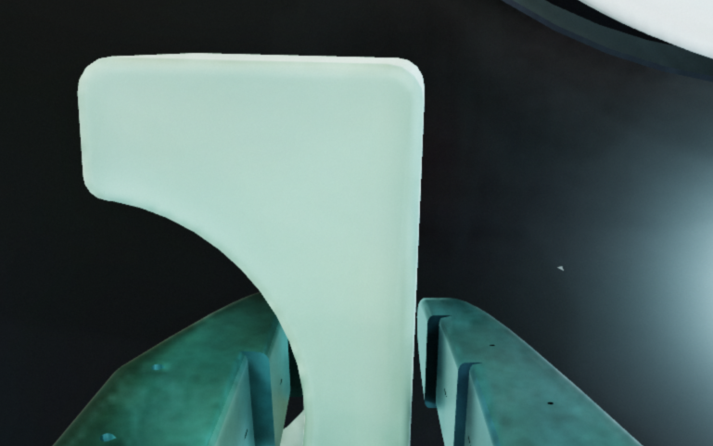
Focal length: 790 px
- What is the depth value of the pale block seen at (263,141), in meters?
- Approx. 0.065 meters
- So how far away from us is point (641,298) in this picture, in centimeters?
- Approx. 15.1 centimeters
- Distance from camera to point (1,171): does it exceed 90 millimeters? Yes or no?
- Yes
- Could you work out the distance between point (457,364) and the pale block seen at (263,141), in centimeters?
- Approx. 2.6 centimeters
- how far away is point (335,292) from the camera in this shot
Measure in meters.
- Approx. 0.068 meters
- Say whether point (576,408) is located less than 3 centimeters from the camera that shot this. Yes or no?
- No
